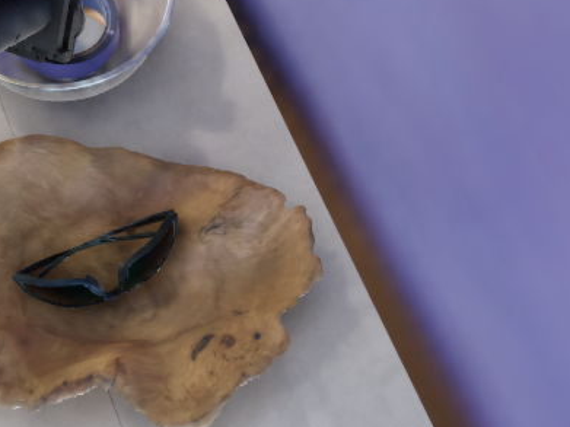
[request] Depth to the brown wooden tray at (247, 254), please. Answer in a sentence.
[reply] Along the camera's viewing axis, the brown wooden tray at (247, 254) is 110.7 cm out.
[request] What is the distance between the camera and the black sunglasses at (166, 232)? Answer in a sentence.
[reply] The range from the camera to the black sunglasses at (166, 232) is 109.1 cm.
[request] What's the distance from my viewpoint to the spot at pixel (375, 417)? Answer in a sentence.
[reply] The camera depth at the spot at pixel (375, 417) is 107.1 cm.
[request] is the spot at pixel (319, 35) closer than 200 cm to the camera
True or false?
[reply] true
